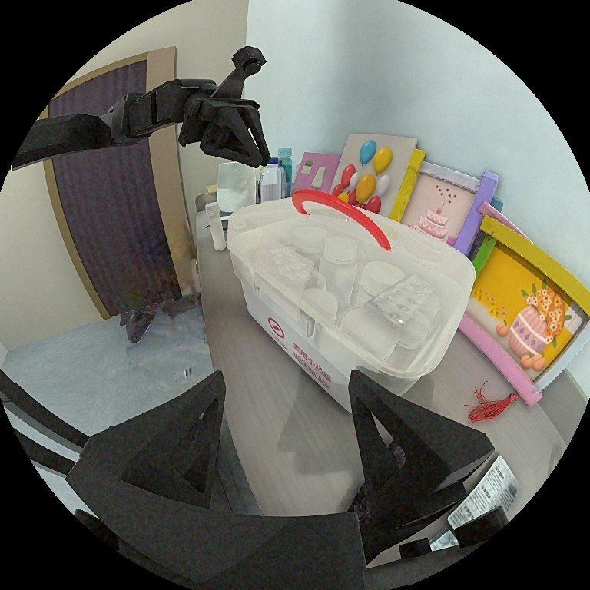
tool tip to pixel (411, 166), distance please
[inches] 14.7 inches
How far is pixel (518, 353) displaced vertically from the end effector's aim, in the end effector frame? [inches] 1.8 inches down
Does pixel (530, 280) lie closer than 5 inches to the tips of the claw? no
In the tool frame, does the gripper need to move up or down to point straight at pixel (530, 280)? up
